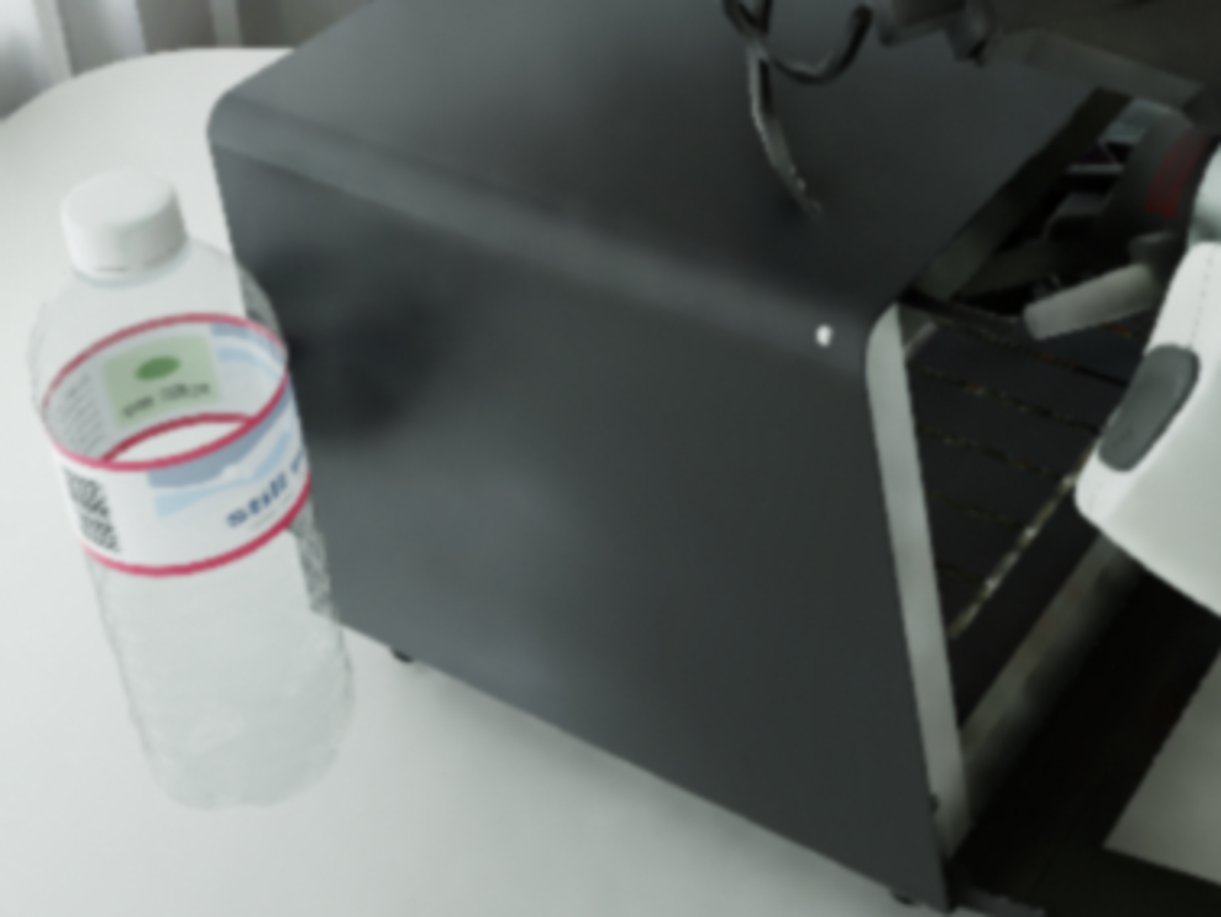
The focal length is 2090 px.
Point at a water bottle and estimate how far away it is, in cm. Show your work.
Position in the image: (188, 511)
Edge pixels: (84, 555), (312, 498)
Apparent span = sqrt((312 - 84)^2 + (555 - 498)^2) = 235 px
Actual span: about 6.0 cm
Depth = focal length * actual span / apparent span = 2090 * 6.0 / 235 = 53.4 cm
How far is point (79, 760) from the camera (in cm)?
62.2
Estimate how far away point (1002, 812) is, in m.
0.558
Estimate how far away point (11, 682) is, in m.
0.649
